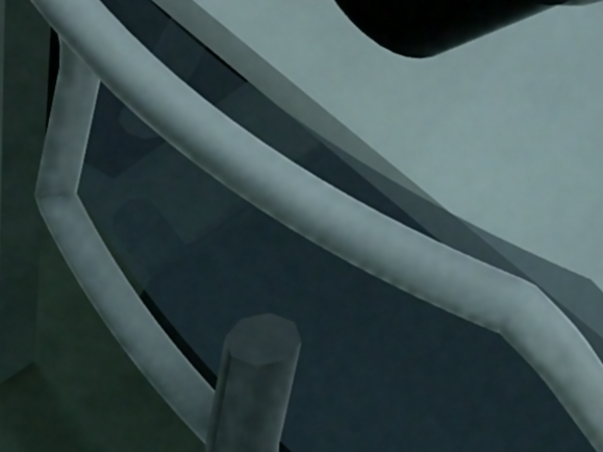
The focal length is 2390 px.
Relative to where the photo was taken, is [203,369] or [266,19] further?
[203,369]

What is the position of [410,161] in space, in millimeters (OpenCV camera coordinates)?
(54, -32, 1181)

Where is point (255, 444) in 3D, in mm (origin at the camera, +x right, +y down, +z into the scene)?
(-24, 115, 1261)

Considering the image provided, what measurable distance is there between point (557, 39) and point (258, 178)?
0.968ft

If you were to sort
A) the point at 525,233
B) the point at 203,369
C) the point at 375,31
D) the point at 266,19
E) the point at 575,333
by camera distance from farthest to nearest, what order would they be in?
the point at 203,369
the point at 266,19
the point at 525,233
the point at 575,333
the point at 375,31

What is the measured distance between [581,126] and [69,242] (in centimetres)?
33.3

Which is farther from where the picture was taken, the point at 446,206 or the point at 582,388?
the point at 446,206

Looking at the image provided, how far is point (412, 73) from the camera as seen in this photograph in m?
1.219

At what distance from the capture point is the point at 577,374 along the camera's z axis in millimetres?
967

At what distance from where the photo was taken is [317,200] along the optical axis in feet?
3.221

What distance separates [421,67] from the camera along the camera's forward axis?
1.221 meters

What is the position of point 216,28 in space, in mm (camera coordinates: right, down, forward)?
(-45, -103, 1249)

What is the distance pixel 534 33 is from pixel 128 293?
0.282m

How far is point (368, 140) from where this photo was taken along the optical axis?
1190 mm

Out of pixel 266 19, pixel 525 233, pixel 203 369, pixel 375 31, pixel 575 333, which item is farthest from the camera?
pixel 203 369

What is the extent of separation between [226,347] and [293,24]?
171 millimetres

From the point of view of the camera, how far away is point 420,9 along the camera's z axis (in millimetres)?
783

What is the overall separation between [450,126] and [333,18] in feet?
0.311

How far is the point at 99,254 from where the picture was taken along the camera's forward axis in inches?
53.85

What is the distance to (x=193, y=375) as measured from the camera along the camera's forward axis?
131.6 centimetres

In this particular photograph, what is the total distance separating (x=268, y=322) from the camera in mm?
1240

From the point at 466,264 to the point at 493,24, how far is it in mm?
188
